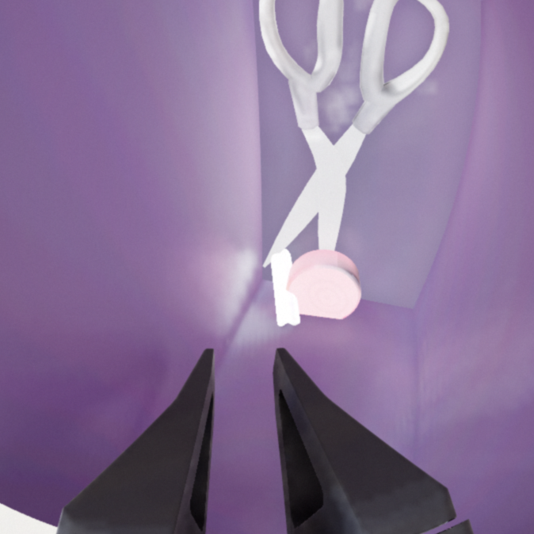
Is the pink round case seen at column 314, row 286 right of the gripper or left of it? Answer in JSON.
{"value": "right"}
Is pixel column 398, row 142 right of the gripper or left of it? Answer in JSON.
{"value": "right"}
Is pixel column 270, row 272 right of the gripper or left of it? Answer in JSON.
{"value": "right"}
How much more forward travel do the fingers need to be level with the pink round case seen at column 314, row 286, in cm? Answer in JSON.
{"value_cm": 7}
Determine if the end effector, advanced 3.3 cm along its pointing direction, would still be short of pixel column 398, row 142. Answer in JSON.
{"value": true}
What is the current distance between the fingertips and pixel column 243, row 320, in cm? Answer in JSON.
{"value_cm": 8}
